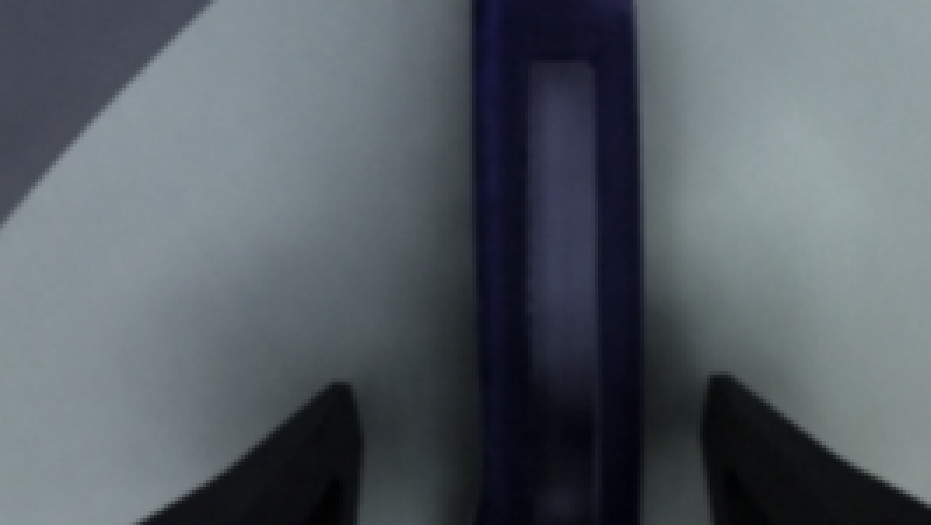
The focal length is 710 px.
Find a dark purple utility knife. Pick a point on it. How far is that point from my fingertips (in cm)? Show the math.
Where the fingertips would meet: at (531, 411), depth ≈ 10.7 cm
Dark purple utility knife: at (544, 50), depth ≈ 10.0 cm
Forward = object depth − fingertip depth = 10.0 − 10.7 = -0.7 cm
Right of the fingertips ≈ 0.2 cm
Down from the fingertips ≈ -5.5 cm
Straight-line distance = √(forward² + right² + down²) = √((-0.7)² + 0.2² + (-5.5)²) = 5.5 cm
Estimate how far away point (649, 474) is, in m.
0.114
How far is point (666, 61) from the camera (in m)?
0.113
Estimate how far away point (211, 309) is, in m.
0.112
